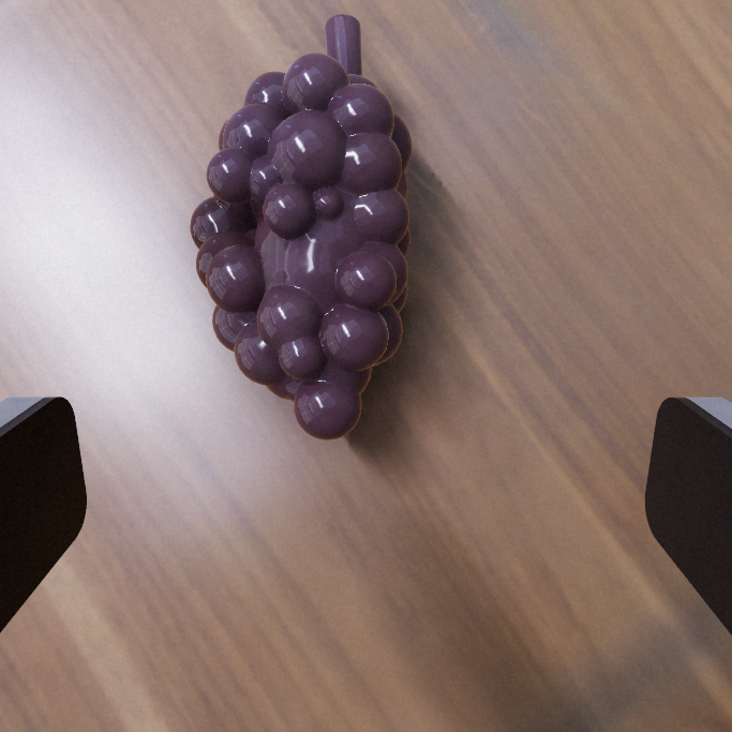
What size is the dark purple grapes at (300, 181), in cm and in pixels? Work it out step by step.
Physical span: about 10.9 cm
Opposite edges: (295, 418), (304, 54)
Apparent span = sqrt((304 - 295)^2 + (418 - 54)^2) = 364 px
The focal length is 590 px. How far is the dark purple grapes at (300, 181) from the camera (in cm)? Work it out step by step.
Depth = focal length * physical span / apparent span = 590 * 10.9 / 364 = 17.7 cm
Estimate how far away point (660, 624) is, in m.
0.211
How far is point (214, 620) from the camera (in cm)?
20.9
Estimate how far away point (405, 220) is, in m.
0.181
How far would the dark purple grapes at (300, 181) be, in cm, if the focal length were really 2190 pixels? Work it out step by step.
Depth = focal length * physical span / apparent span = 2190 * 10.9 / 364 = 65.6 cm
